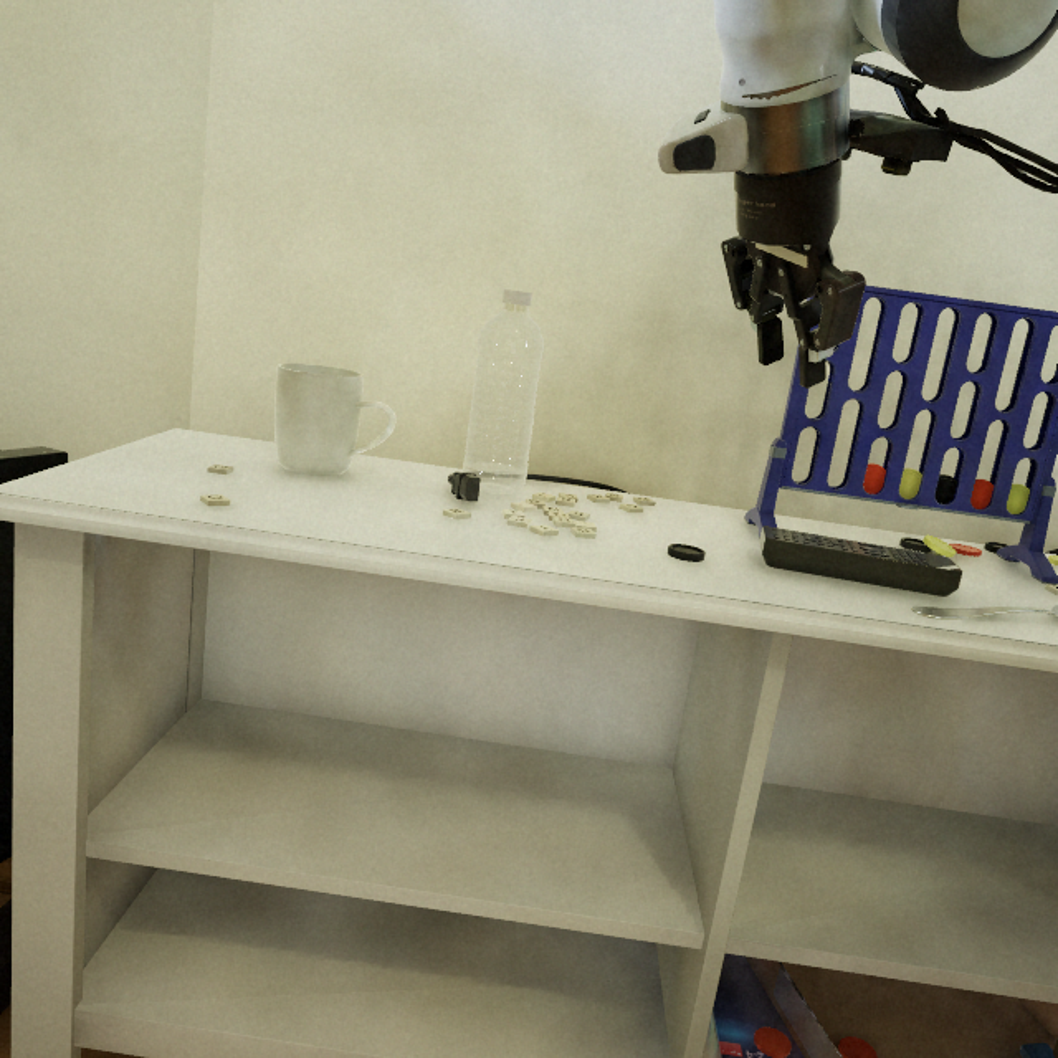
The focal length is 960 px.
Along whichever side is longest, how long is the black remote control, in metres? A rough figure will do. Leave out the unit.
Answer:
0.16
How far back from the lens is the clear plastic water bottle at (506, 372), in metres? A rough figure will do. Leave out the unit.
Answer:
0.92
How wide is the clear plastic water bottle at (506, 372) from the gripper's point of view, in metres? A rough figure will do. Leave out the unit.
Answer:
0.06
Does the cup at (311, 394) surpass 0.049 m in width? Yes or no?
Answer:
yes
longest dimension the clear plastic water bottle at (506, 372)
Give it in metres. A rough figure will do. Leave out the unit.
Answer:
0.18
